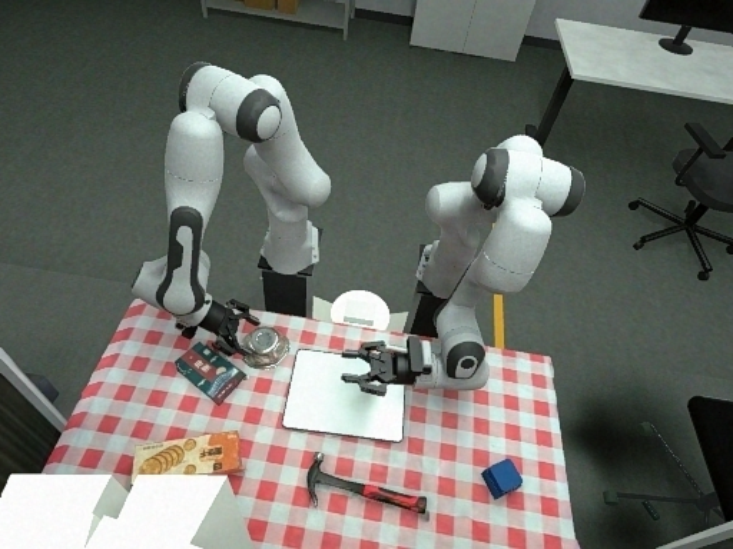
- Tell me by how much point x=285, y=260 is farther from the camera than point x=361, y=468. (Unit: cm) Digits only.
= 31.3
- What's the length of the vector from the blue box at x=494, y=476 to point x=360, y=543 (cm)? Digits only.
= 33.5
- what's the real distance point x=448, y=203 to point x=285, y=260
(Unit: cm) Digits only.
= 52.9
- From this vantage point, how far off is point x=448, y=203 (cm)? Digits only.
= 121.0
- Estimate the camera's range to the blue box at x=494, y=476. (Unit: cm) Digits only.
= 109.9
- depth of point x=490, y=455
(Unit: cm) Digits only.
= 118.8
